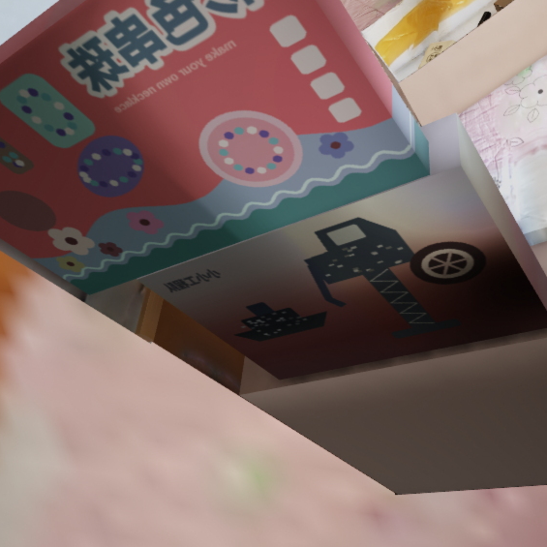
As far as I can tell, the spot at pixel (235,213) is 67.3 centimeters from the camera.
In this image, the depth of the spot at pixel (470,66) is roughly 104.3 centimeters.
Weighing the spot at pixel (331,225) against the spot at pixel (382,325) for camera distance, the nearer is the spot at pixel (331,225).
In terms of distance to the camera, between the spot at pixel (409,238) and the spot at pixel (479,9) the larger belongs to the spot at pixel (479,9).
The z-distance from the camera to the spot at pixel (301,296) is 79.7 centimeters.
A straight line from the spot at pixel (470,66) to the spot at pixel (409,238) would be 51.5 centimeters long.
